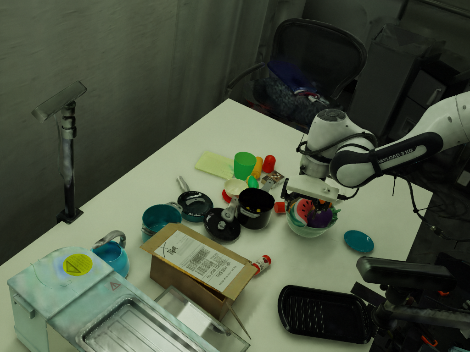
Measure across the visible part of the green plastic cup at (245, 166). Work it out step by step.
Physical size ≈ 9.9 cm
Endpoints: (245, 151), (245, 180)
Size in pixels = 180 − 151 = 29 px
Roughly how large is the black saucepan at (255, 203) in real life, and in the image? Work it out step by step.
Physical size ≈ 13.6 cm
Endpoints: (251, 229), (258, 188)
Size in pixels = √((258 − 251)² + (229 − 188)²) = 42 px
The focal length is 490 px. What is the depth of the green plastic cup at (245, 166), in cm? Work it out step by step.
Depth = focal length × physical size ÷ size in pixels = 490 × 9.9 ÷ 29 = 167.3 cm
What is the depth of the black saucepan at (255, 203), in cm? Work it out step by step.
Depth = focal length × physical size ÷ size in pixels = 490 × 13.6 ÷ 42 = 158.7 cm
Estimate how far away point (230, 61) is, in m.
2.64
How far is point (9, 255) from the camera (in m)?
1.69
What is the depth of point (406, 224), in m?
1.68
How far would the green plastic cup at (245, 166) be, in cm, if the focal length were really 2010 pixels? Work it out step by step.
Depth = focal length × physical size ÷ size in pixels = 2010 × 9.9 ÷ 29 = 686.2 cm
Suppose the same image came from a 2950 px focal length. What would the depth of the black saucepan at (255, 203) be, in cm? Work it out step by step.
Depth = focal length × physical size ÷ size in pixels = 2950 × 13.6 ÷ 42 = 955.2 cm
